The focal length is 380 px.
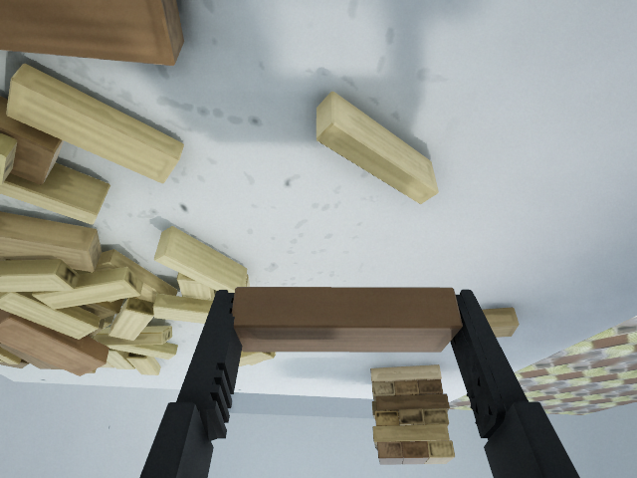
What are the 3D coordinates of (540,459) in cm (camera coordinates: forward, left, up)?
(7.5, -4.4, -4.4)

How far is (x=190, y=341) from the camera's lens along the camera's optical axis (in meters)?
0.314

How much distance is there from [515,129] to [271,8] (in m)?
0.094

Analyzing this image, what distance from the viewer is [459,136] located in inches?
5.47

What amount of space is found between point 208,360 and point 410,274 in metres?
0.150

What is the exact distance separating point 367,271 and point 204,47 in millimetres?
146

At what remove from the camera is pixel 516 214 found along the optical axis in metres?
0.176

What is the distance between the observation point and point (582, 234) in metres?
0.189

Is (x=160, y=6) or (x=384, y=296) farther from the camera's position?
(x=384, y=296)

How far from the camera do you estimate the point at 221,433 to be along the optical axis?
0.096m

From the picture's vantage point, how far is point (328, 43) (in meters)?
0.111

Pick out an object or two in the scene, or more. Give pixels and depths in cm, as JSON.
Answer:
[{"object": "brown wooden block", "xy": [275, 326], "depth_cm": 10.7}]

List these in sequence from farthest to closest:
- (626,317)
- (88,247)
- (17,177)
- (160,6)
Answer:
1. (626,317)
2. (88,247)
3. (17,177)
4. (160,6)

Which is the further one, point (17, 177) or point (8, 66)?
point (17, 177)

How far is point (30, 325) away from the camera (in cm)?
21.2

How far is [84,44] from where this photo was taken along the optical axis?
98mm

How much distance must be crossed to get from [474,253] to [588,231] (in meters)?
0.054

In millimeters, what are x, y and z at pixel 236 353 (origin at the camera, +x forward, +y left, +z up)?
(110, 24, -33)
